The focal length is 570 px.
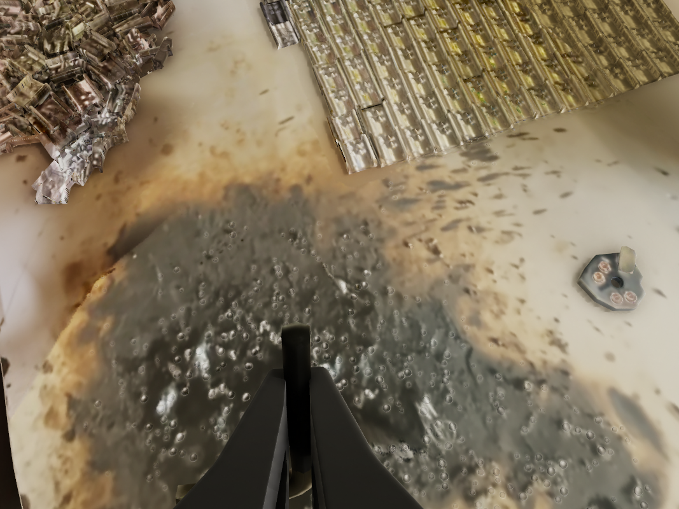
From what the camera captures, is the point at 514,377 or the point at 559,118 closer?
the point at 514,377

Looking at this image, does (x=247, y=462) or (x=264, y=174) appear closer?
(x=247, y=462)

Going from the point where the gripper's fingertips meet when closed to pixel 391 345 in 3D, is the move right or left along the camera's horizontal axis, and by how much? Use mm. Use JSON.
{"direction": "right", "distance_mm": 28}

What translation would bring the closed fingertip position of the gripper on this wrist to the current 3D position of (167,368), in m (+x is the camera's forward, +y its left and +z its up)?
(0.110, 0.059, -0.018)

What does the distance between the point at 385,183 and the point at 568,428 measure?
0.123 m

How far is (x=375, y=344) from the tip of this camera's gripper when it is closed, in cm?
11.4

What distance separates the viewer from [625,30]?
27.9cm

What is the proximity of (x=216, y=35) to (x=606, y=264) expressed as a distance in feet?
0.710

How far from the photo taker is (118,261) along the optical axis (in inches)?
9.48

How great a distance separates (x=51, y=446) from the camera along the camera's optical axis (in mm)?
211

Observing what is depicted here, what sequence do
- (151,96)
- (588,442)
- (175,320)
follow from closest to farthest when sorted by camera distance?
(588,442) < (175,320) < (151,96)

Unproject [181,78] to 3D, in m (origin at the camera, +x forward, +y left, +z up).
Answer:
(0.280, 0.078, 0.087)

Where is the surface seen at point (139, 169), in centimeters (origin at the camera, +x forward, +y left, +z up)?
(25.9, 9.2, 3.9)

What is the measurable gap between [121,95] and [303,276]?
0.429 feet

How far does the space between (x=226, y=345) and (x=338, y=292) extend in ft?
0.162

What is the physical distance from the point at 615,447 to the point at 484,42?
19.4 cm

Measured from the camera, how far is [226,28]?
29.3 cm

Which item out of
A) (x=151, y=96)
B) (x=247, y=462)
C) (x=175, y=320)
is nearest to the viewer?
(x=247, y=462)

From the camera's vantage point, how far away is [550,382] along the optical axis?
21.5 centimetres

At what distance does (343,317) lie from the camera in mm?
228

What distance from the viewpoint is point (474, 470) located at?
0.666 ft

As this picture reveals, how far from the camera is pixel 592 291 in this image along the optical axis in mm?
225

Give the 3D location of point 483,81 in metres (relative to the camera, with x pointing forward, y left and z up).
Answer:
(0.272, -0.069, 0.083)

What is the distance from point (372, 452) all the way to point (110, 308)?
184mm

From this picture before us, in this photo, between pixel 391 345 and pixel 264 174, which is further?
pixel 264 174

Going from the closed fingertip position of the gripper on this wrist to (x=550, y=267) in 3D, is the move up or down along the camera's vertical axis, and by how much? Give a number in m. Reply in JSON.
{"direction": "up", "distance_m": 0.022}

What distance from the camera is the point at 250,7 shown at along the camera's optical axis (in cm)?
29.8
